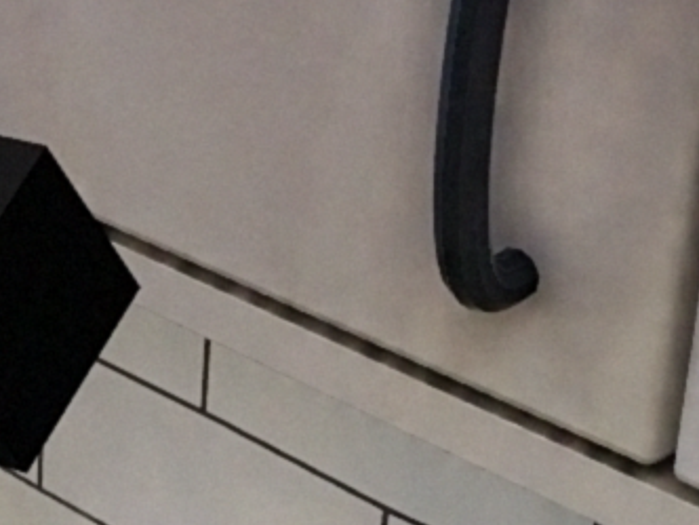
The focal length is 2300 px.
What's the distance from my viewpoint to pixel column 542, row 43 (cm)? ~29.9 cm.
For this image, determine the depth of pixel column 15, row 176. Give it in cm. ~23.6 cm.
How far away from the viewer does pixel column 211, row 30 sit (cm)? ~34.1 cm.
